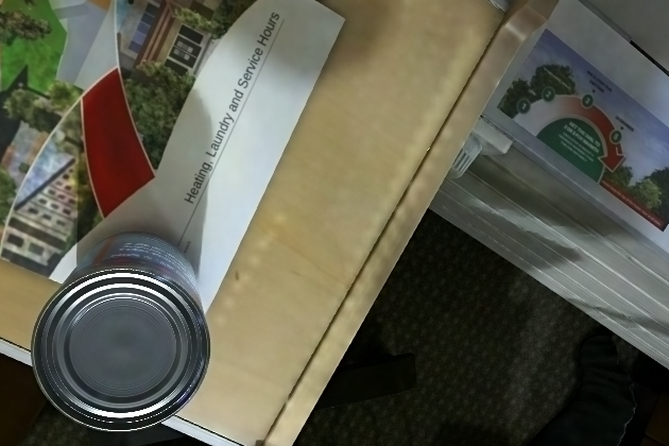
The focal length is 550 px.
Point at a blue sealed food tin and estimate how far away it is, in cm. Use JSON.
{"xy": [103, 333], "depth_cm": 23.3}
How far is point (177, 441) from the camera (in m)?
1.104
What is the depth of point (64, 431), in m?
1.062
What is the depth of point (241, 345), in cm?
36.1
